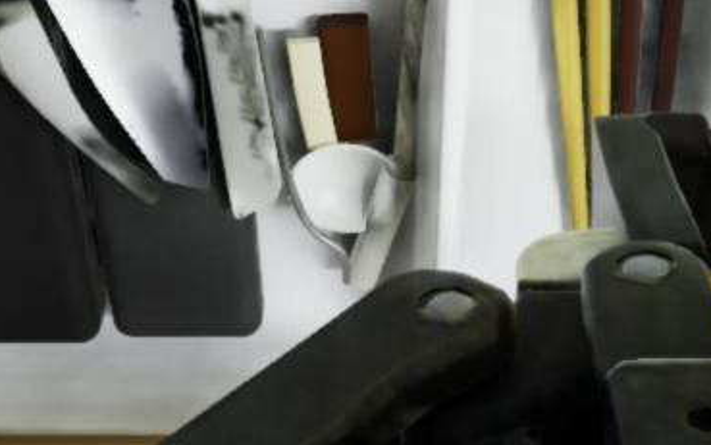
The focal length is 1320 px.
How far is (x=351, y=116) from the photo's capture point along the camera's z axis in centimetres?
42.8

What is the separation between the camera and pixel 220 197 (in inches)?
17.21

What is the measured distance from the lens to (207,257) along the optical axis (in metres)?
0.455

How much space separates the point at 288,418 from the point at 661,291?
36 millimetres

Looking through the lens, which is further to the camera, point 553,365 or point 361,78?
point 361,78

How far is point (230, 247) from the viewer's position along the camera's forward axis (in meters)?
0.452

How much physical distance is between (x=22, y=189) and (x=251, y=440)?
0.347 metres

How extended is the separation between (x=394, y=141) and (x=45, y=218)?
11.8cm

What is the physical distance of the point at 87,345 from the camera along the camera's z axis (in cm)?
50.7

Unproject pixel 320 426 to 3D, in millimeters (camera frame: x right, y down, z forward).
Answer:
(-3, 16, 102)

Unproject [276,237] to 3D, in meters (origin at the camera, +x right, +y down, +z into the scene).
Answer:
(-0.028, 0.005, 0.478)

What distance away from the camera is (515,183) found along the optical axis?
0.459 meters

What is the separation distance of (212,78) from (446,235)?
0.088m

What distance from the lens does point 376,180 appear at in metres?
0.448

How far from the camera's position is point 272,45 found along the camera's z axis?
0.422 m
